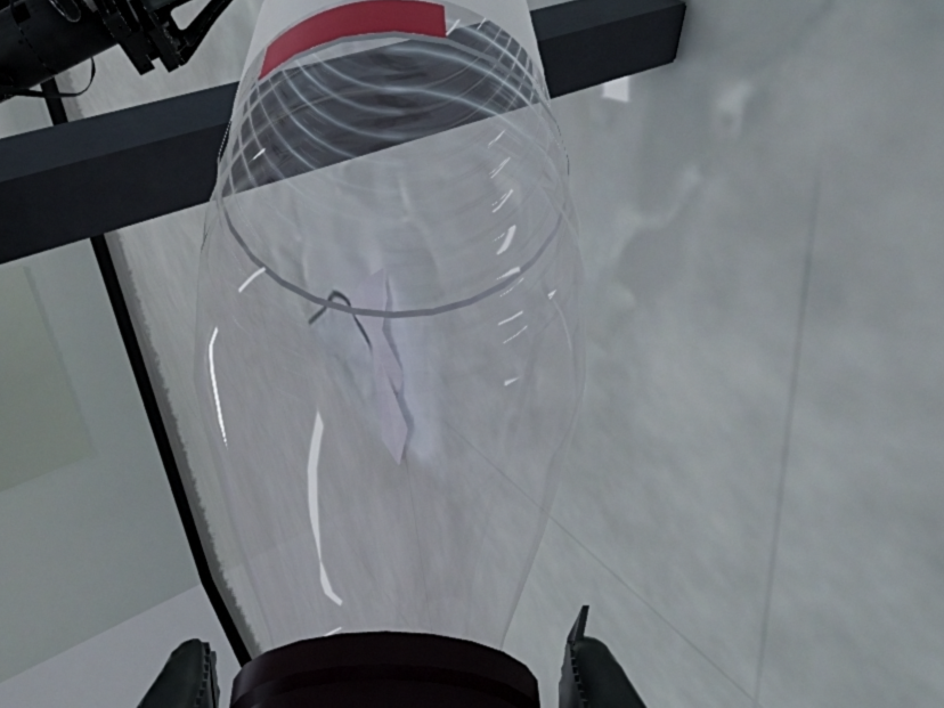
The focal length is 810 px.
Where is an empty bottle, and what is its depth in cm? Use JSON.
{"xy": [400, 262], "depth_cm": 9.8}
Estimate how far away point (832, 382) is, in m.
0.651
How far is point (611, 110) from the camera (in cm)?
77.1
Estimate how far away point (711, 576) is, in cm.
86.9
